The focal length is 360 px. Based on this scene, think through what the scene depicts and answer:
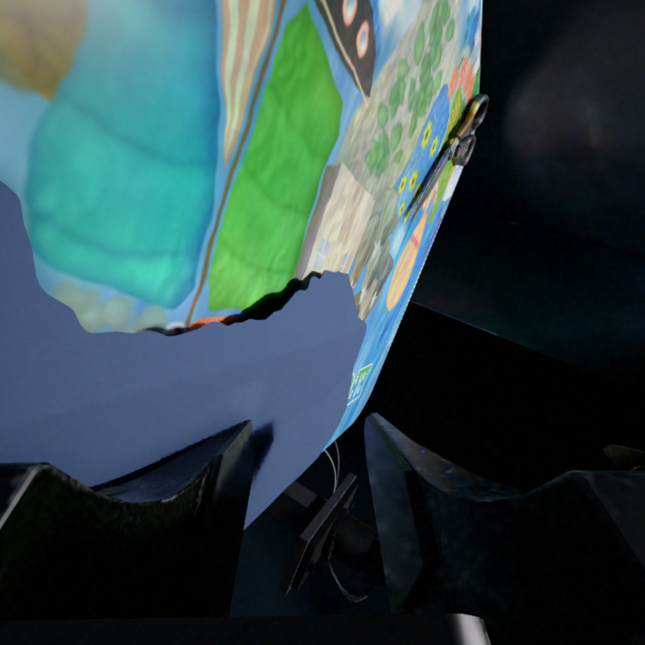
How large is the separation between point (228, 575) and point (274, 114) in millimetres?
140

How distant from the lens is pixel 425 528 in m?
0.08

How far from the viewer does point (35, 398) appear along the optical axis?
6.1 cm

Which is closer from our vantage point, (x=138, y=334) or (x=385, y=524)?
(x=138, y=334)

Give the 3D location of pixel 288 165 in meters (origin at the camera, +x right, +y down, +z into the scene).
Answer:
(-0.013, -0.058, 0.131)

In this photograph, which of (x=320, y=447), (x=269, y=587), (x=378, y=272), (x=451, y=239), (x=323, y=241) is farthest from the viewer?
(x=269, y=587)

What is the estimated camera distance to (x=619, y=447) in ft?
1.58

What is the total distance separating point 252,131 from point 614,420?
155.7 centimetres

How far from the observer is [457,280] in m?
0.72

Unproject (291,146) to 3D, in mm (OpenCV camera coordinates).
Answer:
(-11, -63, 128)

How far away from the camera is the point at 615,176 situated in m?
0.44

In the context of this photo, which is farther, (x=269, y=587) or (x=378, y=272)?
(x=269, y=587)

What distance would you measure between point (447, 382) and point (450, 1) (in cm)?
128.3

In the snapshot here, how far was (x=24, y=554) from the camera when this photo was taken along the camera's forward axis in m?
0.03

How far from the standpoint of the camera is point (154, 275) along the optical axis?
0.320 ft

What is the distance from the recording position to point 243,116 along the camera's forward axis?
0.10 meters

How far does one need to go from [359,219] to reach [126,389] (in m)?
0.17
